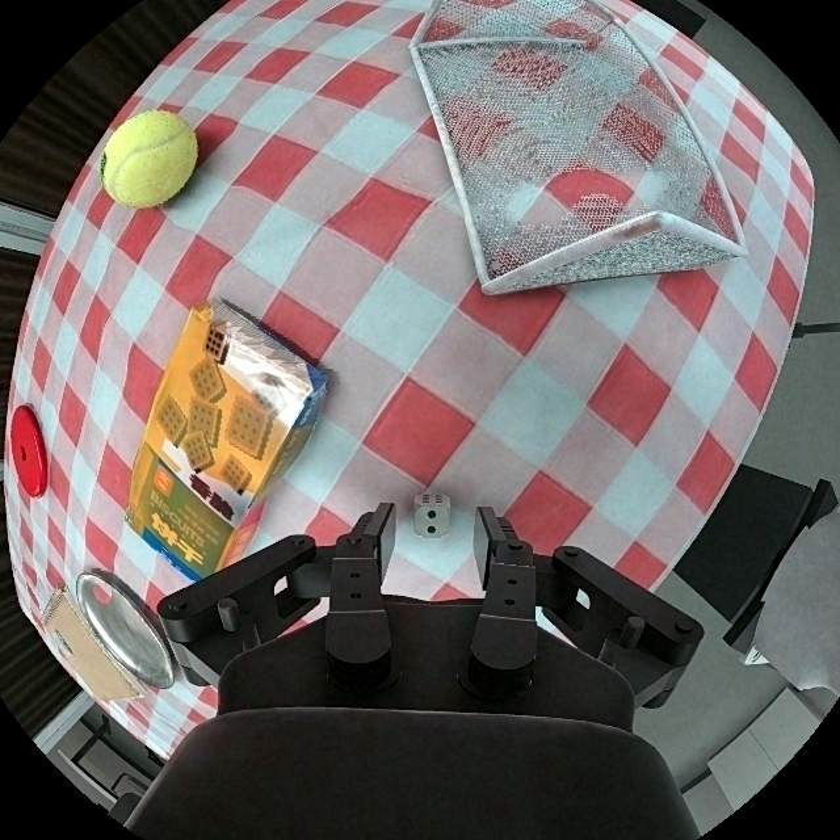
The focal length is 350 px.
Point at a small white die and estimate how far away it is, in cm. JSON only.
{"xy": [436, 520], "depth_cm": 15.6}
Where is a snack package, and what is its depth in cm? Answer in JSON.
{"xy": [193, 466], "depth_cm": 15.4}
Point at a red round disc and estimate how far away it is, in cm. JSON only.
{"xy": [32, 463], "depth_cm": 18.2}
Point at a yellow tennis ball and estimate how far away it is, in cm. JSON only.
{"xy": [162, 158], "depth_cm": 11.4}
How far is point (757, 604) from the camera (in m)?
0.164
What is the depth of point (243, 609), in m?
0.074
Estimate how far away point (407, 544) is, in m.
0.177
